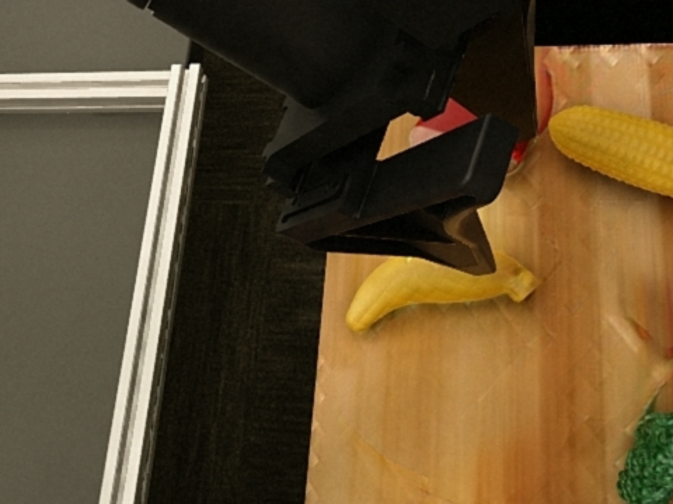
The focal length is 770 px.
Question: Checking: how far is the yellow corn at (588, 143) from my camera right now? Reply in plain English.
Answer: The distance between the lens and the yellow corn at (588, 143) is 16.1 inches.

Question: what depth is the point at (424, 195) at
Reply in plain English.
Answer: Looking through the camera, the point at (424, 195) is about 7.8 inches away.

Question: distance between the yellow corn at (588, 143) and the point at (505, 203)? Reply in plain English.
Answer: The direct distance between the yellow corn at (588, 143) and the point at (505, 203) works out to 2.1 inches.

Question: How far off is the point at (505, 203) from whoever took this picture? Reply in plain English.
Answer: The camera's distance to the point at (505, 203) comes out to 17.0 inches.

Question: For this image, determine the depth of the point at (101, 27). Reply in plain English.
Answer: The point at (101, 27) is at a depth of 21.3 inches.

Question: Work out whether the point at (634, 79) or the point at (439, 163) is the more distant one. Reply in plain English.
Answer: Between the point at (439, 163) and the point at (634, 79), the one that lies farther from the camera is the point at (634, 79).

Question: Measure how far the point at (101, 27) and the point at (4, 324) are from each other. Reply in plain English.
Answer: The Euclidean distance from the point at (101, 27) to the point at (4, 324) measures 8.8 inches.

